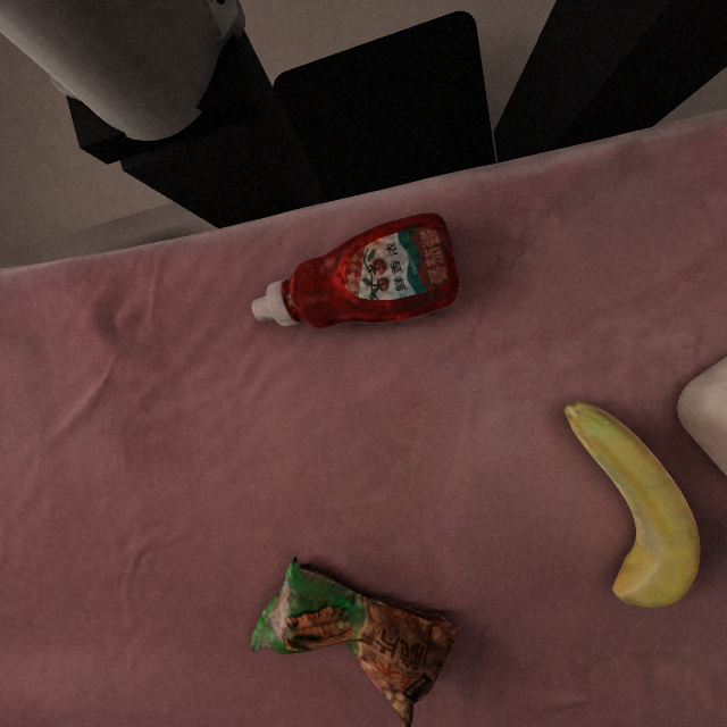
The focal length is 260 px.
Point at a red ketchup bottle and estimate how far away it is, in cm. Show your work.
Pixel: (383, 258)
Opposite edges: (282, 299), (454, 256)
Apparent size = √((454 − 282)² + (299 − 256)²) = 177 px
Physical size ≈ 14.1 cm
Distance from the camera = focal length × physical size ÷ apparent size = 260 × 14.1 ÷ 177 = 20.7 cm
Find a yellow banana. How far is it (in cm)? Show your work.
Pixel: (650, 585)
Opposite edges: (617, 419), (667, 605)
Apparent size = √((667 − 617)² + (605 − 419)²) = 193 px
Physical size ≈ 15.6 cm
Distance from the camera = focal length × physical size ÷ apparent size = 260 × 15.6 ÷ 193 = 21.0 cm
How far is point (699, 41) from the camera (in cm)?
24.7
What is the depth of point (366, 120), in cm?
74.7
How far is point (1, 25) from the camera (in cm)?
17.7
